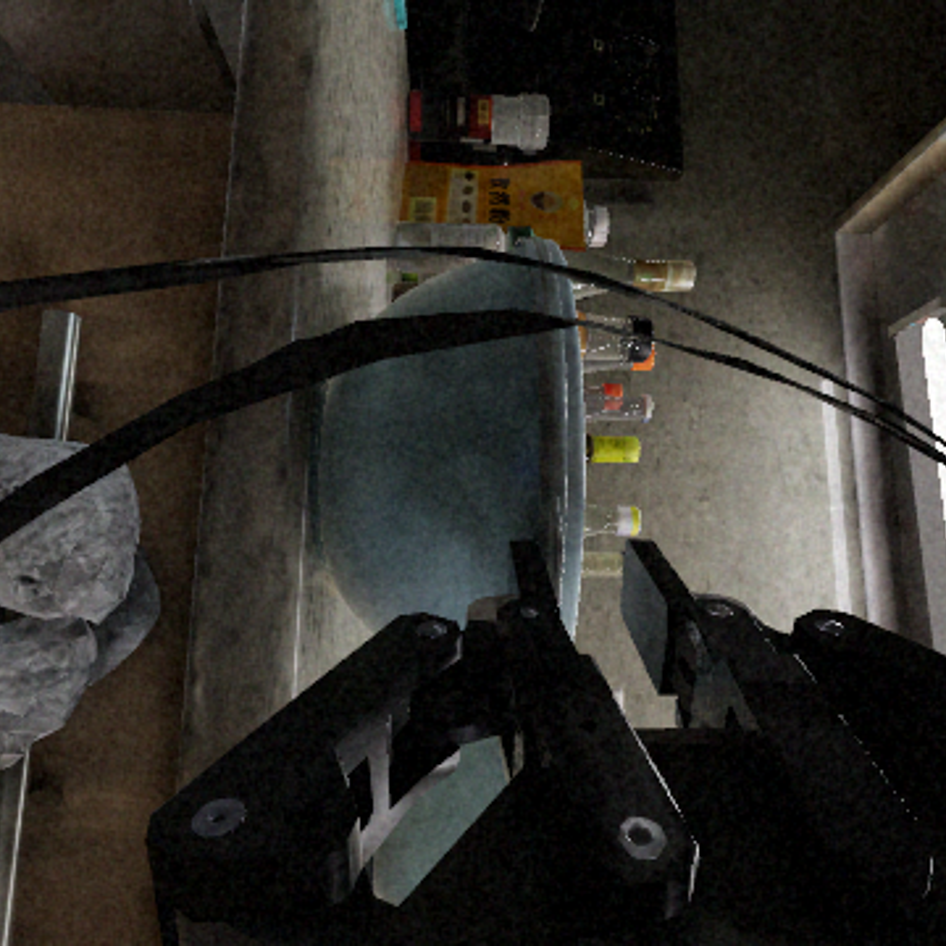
The side offset from the fingertips to the spot at x=88, y=734 works out to 0.165 m to the left.
The approach depth from the fingertips to the spot at x=88, y=734 is about 0.052 m.
On the wrist cam picture, the spot at x=88, y=734 is away from where the fingers aim, vertically, by 0.082 m down.
